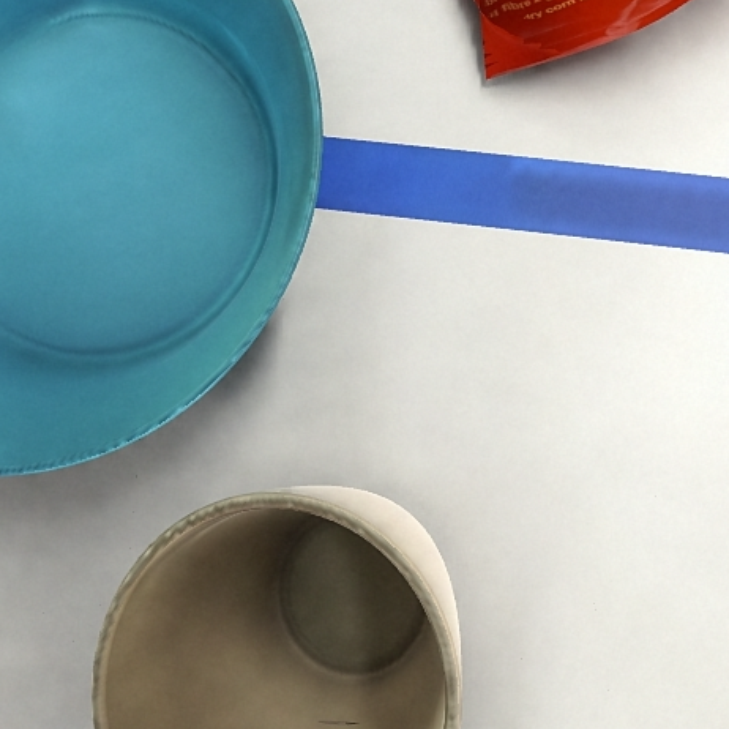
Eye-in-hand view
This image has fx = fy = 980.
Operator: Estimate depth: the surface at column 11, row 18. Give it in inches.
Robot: Around 12.8 in
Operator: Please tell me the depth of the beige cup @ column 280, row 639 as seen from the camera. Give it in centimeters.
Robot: Around 31.2 cm
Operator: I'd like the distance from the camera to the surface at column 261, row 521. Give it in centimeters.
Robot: Around 27.5 cm
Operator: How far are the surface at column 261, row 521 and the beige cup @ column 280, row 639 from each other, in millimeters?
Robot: Around 55 mm
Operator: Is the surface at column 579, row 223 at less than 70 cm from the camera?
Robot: Yes
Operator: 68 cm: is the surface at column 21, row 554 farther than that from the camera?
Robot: No
